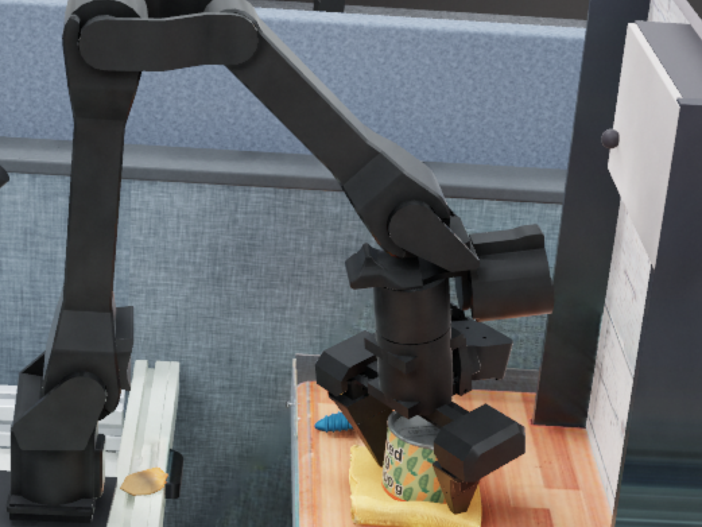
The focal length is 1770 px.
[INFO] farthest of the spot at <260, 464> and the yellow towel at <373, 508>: the spot at <260, 464>
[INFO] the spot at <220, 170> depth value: 5 ft
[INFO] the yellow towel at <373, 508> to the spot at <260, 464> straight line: 1 ft
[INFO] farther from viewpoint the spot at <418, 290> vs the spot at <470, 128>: the spot at <470, 128>
